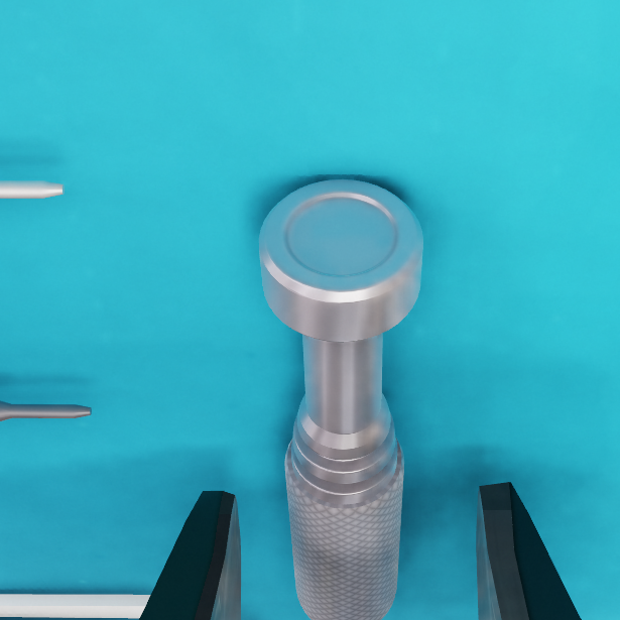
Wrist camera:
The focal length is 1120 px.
The real-world distance between the point at (106, 427) and the point at (15, 100) is approximately 6 cm.
The point at (605, 212) appears at a camera distance of 12 cm.
The 3D distance between the point at (510, 170) and the grey screwdriver located at (347, 525) comes to 5 cm.
Looking through the camera, the grey screwdriver located at (347, 525) is about 15 cm away.
The actual distance between the point at (52, 606) and the point at (277, 314) is close to 10 cm.
As the crow flies, the point at (299, 248) to the point at (605, 212) is 4 cm.
In this image, the depth of the point at (510, 170) is roughly 12 cm.
From the lens, the point at (299, 248) is about 12 cm away.
